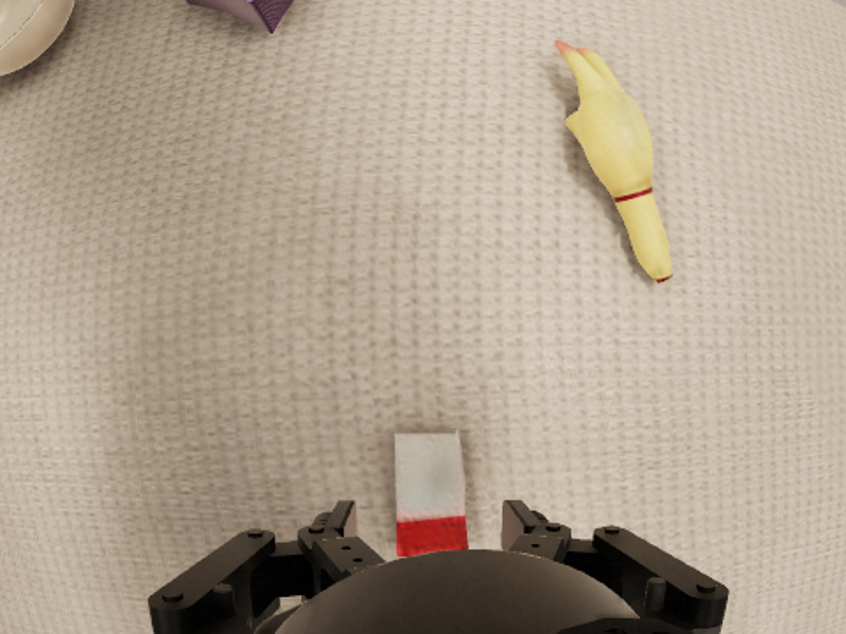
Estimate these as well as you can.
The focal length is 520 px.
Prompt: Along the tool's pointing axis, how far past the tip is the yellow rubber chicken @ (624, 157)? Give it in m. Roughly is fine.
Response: 0.05 meters.

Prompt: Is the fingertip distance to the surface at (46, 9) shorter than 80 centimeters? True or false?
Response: True.

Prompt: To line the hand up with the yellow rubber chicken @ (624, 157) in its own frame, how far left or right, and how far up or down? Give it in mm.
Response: 103 millimeters to the right; 171 millimeters up.

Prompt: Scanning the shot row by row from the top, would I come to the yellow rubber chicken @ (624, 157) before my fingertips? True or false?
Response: True.

